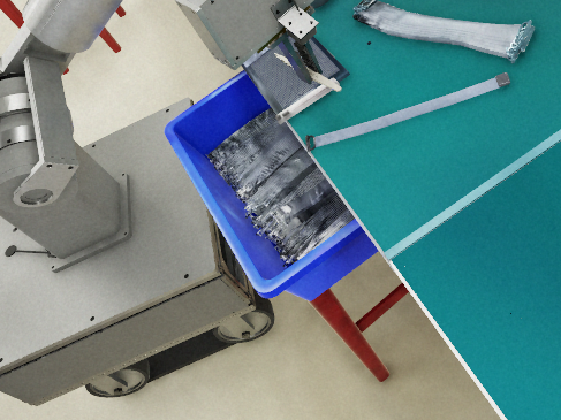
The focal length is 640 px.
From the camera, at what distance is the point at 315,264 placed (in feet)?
2.777

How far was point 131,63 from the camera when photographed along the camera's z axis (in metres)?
2.492

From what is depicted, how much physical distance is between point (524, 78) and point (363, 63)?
211 millimetres

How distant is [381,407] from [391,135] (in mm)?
816

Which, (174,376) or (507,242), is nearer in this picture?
(507,242)

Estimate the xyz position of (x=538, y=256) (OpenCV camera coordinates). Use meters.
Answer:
(0.237, 0.042, 0.572)

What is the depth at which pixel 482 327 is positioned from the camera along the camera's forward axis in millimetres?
561

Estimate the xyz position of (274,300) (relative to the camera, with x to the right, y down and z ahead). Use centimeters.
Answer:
(-1.0, 22.3, 162.1)

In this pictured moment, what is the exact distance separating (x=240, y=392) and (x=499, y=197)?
41.25 inches

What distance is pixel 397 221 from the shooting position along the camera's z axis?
25.86 inches

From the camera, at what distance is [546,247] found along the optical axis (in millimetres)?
573

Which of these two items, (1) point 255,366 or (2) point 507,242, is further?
(1) point 255,366

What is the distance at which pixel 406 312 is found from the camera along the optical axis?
1452 millimetres

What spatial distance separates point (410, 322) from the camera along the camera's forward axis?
4.705ft

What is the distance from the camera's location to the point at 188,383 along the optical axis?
160.0cm

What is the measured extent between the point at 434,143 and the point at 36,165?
1.325ft

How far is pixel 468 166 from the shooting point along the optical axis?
65.6 cm

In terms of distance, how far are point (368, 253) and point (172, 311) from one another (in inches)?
19.17

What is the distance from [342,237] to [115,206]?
68.2cm

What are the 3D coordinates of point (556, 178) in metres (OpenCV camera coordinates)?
(0.272, -0.030, 0.604)
